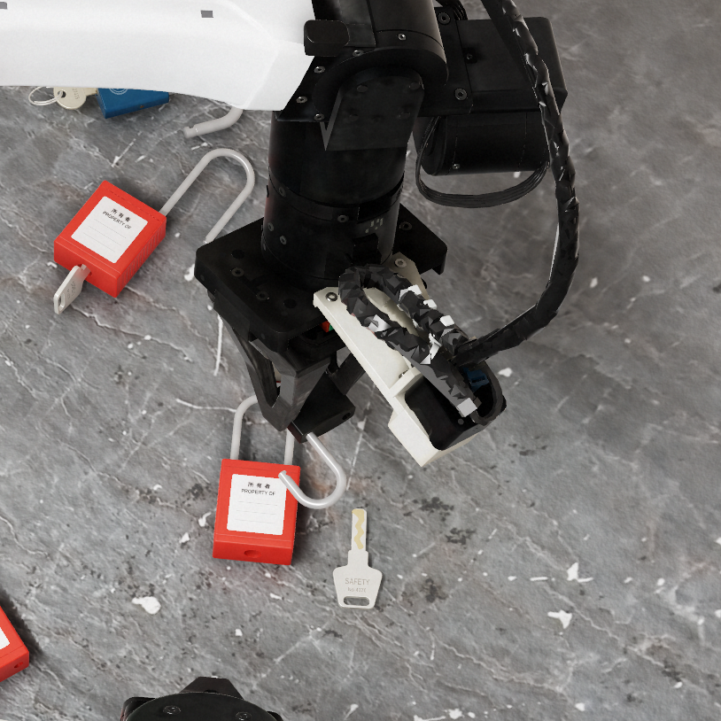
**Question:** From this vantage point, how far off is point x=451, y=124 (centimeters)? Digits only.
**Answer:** 148

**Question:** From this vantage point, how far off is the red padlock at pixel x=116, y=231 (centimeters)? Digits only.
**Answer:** 170

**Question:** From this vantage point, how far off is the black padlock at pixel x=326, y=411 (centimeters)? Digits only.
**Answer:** 161

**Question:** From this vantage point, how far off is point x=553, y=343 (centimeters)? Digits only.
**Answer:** 172

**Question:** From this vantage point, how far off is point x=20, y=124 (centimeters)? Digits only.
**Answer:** 175

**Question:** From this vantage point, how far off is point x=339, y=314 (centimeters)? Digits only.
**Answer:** 152

